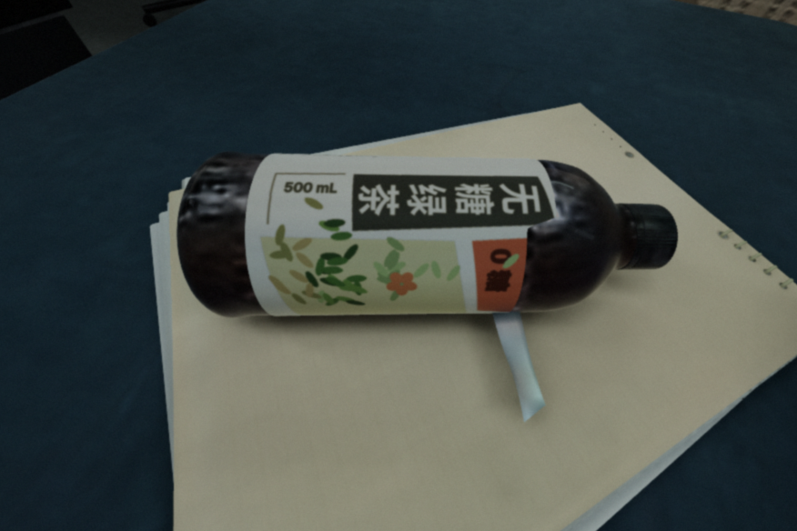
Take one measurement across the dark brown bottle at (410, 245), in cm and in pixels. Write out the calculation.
True size ≈ 14.1 cm
Edge pixels: (195, 171), (577, 303)
Size in the image = sqrt((577 - 195)^2 + (303 - 171)^2) = 404 px
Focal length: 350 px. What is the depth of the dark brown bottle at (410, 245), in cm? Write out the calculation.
Distance from the camera = focal length * true size / size in the image = 350 * 14.1 / 404 = 12.2 cm
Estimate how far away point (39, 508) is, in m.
0.114
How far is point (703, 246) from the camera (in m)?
0.202
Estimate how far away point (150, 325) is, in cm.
15.4
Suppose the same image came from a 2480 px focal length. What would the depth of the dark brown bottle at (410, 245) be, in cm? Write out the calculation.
Distance from the camera = focal length * true size / size in the image = 2480 * 14.1 / 404 = 86.6 cm
